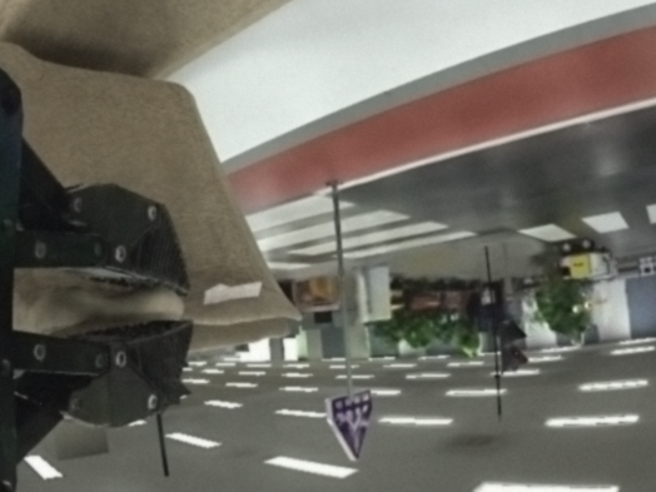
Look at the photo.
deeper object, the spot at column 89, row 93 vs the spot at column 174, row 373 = the spot at column 89, row 93
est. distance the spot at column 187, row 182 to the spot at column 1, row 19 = 18.7 centimeters
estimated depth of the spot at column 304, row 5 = 31.1 centimeters
